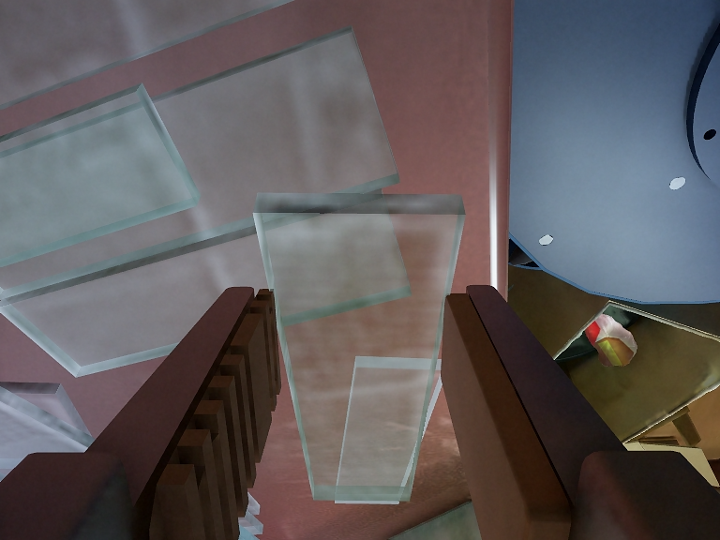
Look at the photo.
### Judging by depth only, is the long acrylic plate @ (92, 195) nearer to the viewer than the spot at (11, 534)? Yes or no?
no

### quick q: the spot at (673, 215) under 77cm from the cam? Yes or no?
yes

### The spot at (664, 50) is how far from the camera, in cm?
34.5cm, roughly.

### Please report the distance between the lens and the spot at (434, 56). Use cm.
About 8.8cm.

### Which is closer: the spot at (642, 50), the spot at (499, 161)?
The spot at (499, 161) is the nearer one.

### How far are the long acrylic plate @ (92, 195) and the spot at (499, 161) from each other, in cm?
Estimated: 8.2cm.

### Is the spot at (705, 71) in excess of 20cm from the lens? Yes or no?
yes

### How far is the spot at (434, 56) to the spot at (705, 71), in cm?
Just about 36.0cm.

